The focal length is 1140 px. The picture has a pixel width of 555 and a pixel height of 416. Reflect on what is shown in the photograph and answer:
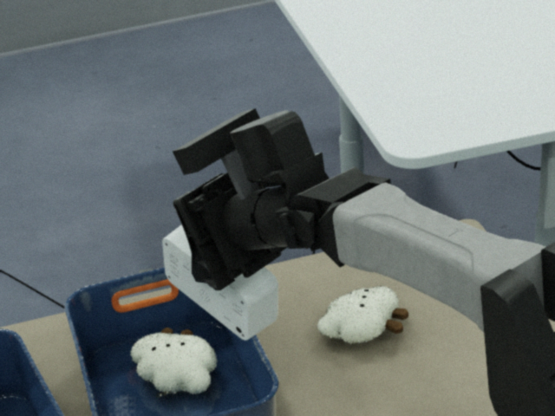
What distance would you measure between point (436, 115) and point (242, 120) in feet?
3.71

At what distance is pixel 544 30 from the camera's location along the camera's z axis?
2439 millimetres

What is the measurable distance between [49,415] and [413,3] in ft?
5.35

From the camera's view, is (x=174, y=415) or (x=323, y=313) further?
(x=323, y=313)

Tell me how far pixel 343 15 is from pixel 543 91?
0.57m

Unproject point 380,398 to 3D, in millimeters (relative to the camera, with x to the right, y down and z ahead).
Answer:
(119, 221, 1321)

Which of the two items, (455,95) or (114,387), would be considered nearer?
(114,387)

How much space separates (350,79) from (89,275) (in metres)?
1.14

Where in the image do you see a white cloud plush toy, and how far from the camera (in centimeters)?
(360, 304), 139.4 centimeters

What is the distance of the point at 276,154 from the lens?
39.48 inches

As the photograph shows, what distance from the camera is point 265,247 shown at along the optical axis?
3.547 feet

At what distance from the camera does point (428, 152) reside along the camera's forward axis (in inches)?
80.86

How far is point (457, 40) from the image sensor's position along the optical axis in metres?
2.43

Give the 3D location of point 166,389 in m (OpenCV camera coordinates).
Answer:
(-0.130, 0.212, 1.327)

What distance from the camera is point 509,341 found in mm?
792

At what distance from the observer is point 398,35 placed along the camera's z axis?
2477 millimetres

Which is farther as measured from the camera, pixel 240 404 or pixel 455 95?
pixel 455 95

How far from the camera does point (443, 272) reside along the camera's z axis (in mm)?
859
